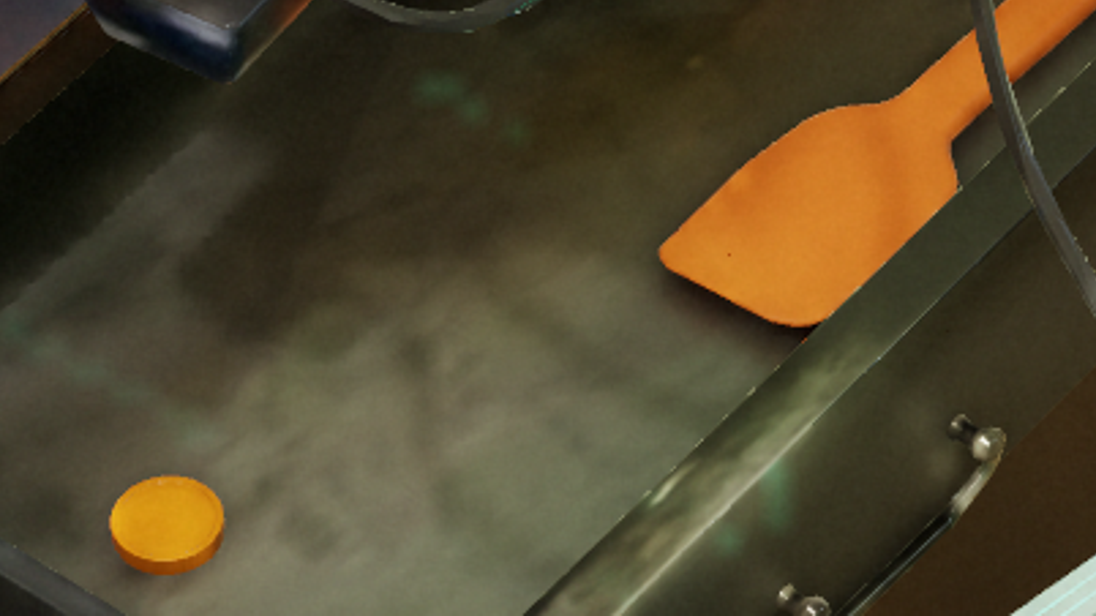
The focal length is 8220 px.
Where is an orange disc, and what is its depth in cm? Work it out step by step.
Position in the image: (184, 527)
Opposite edges: (111, 526), (223, 526)
Apparent span = 223 - 111 = 112 px
Physical span ≈ 3.1 cm
Distance from the camera = focal length * physical span / apparent span = 8220 * 3.1 / 112 = 227.5 cm
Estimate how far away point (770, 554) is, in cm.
221.6
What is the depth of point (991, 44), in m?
1.916
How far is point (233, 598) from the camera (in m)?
2.279
